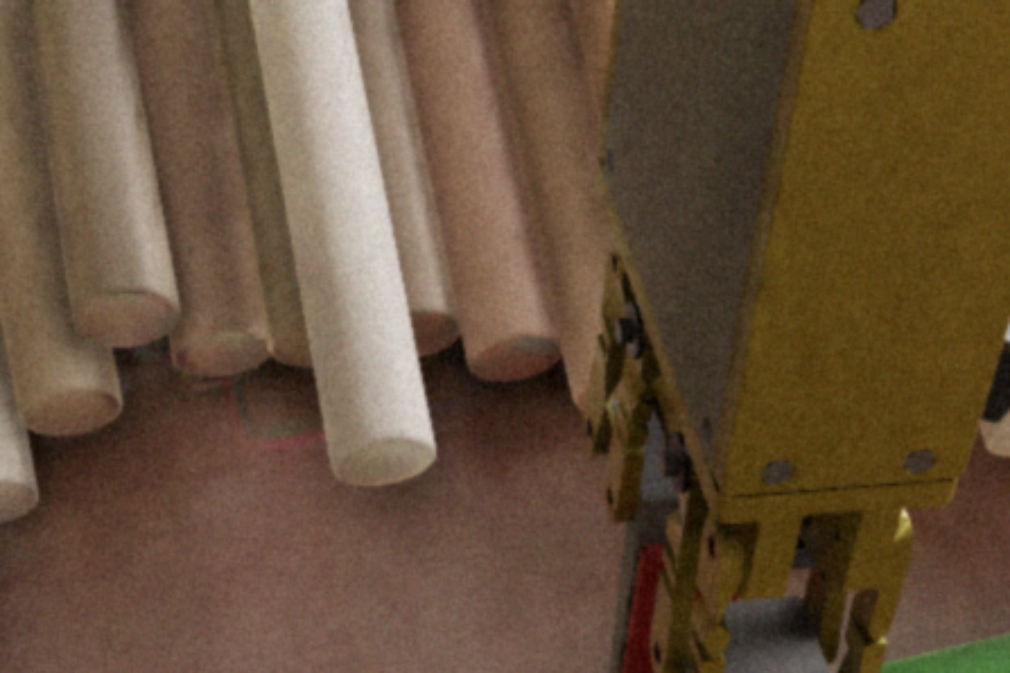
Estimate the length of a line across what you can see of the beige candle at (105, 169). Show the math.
Real size ≈ 2.3 cm
Edge pixels: (52, 177), (153, 162)
Apparent size = √((153 - 52)² + (177 - 162)²) = 102 px
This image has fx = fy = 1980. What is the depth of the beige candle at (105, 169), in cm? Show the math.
Depth = focal length · real size / apparent size = 1980 · 2.3 / 102 = 44.6 cm
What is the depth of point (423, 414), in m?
0.446
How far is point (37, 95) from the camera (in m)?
0.493
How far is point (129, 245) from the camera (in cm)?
46.0
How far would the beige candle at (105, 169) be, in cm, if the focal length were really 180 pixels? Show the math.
Depth = focal length · real size / apparent size = 180 · 2.3 / 102 = 4.1 cm
